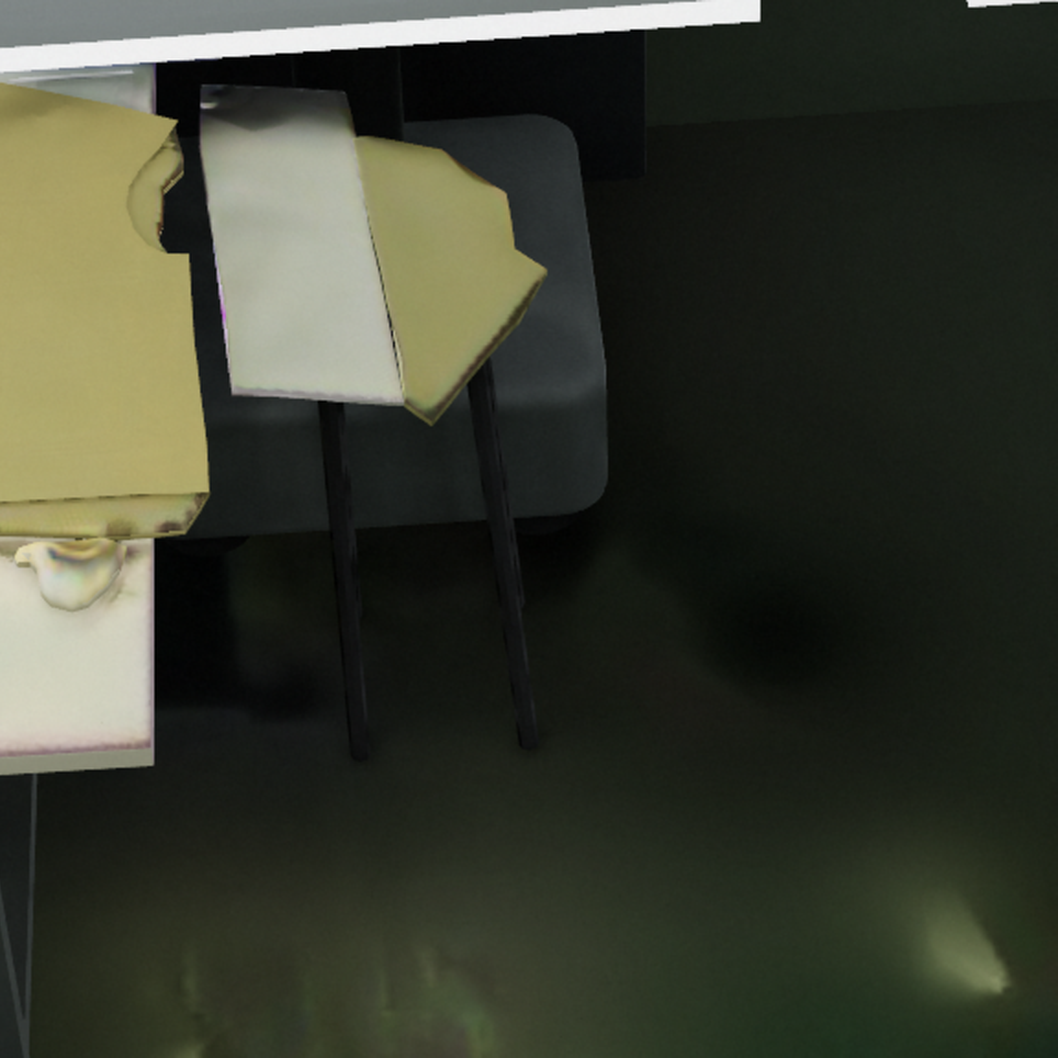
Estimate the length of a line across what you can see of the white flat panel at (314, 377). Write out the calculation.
True size ~ 73.6 cm
Edge pixels: (269, 86), (367, 713)
Size in pixels = sqrt((367 - 269)**2 + (713 - 86)**2) = 635 px
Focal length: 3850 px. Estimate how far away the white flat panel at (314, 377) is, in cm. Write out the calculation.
Distance from the camera = focal length * true size / size in pixels = 3850 * 73.6 / 635 = 446.2 cm
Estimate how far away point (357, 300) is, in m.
4.144
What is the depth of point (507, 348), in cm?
467.0
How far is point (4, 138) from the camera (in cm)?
419.5
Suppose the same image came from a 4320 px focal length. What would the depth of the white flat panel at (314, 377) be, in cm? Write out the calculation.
Distance from the camera = focal length * true size / size in pixels = 4320 * 73.6 / 635 = 500.7 cm
